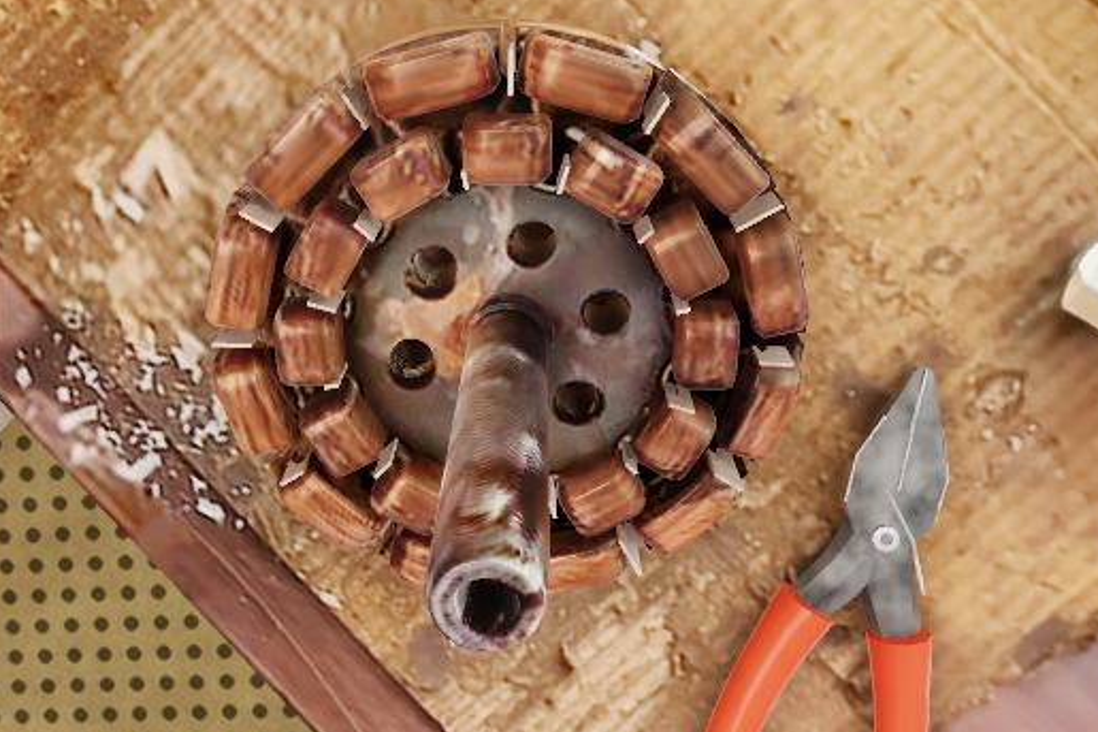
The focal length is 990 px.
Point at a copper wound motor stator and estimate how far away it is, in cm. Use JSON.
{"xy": [401, 122], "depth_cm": 19.8}
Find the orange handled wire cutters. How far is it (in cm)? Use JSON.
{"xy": [907, 436], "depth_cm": 24.3}
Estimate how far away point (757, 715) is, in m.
0.251
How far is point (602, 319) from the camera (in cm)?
22.2
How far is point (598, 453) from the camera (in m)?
0.226
